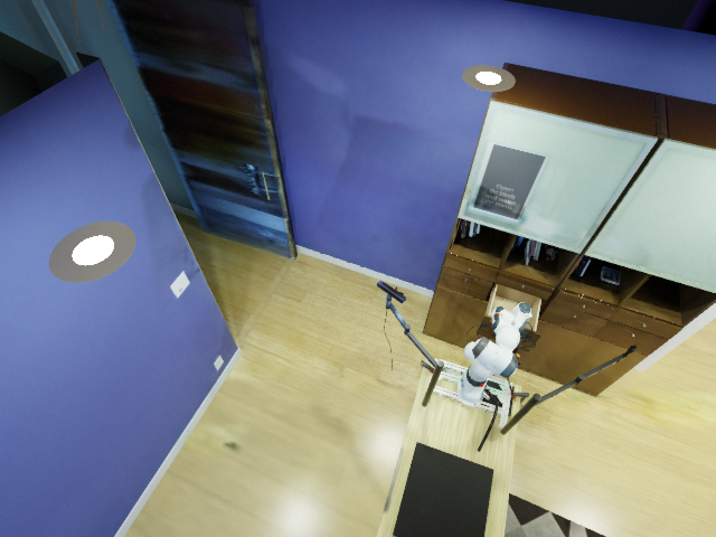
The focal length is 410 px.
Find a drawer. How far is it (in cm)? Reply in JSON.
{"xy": [462, 282], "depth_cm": 287.3}
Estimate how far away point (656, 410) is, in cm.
320.0
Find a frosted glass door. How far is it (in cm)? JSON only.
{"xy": [580, 169], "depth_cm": 194.0}
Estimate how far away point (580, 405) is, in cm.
321.4
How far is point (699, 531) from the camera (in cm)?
270.7
